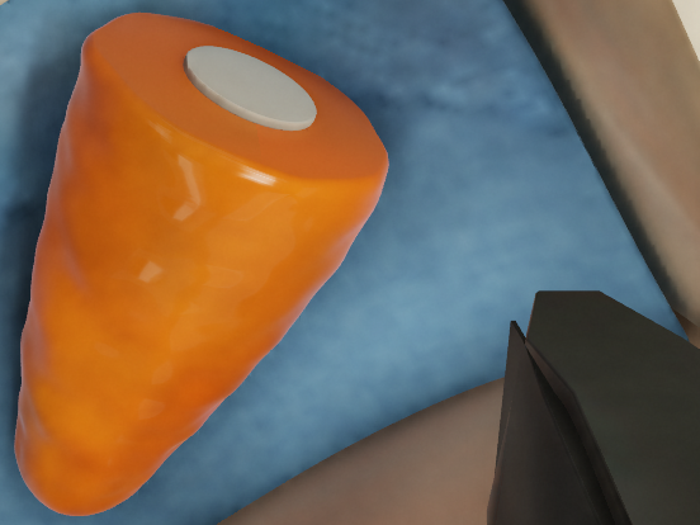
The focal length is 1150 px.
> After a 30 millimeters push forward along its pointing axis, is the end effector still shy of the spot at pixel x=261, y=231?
no
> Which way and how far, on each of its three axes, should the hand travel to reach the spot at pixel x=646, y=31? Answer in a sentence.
The spot at pixel x=646, y=31 is 34 millimeters right, 26 millimeters up and 18 millimeters forward.
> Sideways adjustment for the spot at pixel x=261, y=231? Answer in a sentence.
It's 4 millimeters right.
